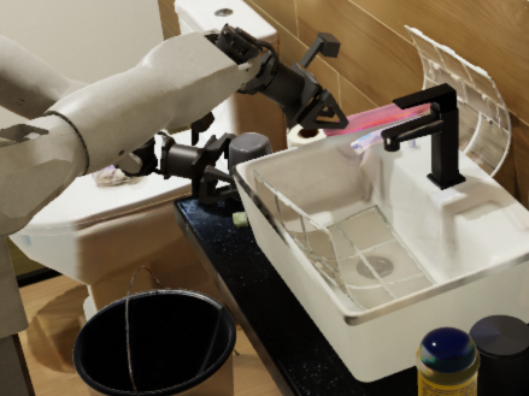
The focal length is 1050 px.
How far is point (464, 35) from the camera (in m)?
1.73
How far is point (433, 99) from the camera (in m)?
1.45
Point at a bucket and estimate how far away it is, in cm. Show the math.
Location: (153, 350)
Opposite edges: (76, 337), (235, 337)
Size in the image = 235 − 76 = 159 px
True size ≈ 33.9 cm
Depth = focal length × true size / size in the image = 1050 × 33.9 / 159 = 223.9 cm
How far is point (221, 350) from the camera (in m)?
2.30
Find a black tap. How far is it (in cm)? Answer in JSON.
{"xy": [442, 163], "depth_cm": 150.5}
